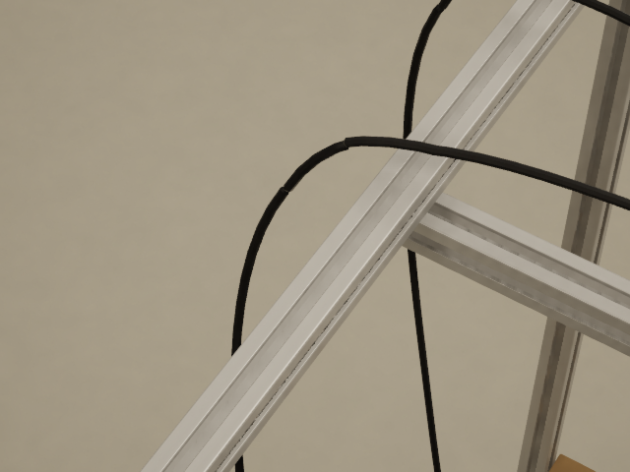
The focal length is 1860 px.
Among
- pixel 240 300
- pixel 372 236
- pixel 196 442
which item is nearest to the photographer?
pixel 196 442

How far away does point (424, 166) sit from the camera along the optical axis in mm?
738

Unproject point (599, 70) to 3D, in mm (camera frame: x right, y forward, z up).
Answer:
(151, 982, 88)

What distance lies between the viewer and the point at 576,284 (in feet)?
2.386

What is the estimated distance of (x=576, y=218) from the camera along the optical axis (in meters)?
1.075

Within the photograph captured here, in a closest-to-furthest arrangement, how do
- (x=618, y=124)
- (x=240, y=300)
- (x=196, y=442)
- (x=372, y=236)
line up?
(x=196, y=442)
(x=372, y=236)
(x=240, y=300)
(x=618, y=124)

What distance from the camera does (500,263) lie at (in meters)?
0.734

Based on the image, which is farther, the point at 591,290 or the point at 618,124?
the point at 618,124

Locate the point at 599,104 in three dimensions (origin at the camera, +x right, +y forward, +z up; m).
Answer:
(0.154, 0.999, 0.071)

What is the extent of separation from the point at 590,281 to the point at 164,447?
0.623 feet

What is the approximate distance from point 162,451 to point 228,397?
36 millimetres

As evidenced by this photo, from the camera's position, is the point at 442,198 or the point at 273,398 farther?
the point at 442,198

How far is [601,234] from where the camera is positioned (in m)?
1.093

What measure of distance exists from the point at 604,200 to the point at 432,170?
77 millimetres

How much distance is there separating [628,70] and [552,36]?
0.177 metres

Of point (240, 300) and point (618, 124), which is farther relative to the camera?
point (618, 124)

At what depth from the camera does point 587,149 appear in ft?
3.378

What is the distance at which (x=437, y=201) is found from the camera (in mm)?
753

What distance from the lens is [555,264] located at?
2.426 ft

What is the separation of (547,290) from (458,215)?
0.163 feet

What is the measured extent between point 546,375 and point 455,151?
521mm

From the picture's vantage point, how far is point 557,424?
1238 millimetres

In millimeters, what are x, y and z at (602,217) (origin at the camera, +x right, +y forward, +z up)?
(166, 1069, 11)
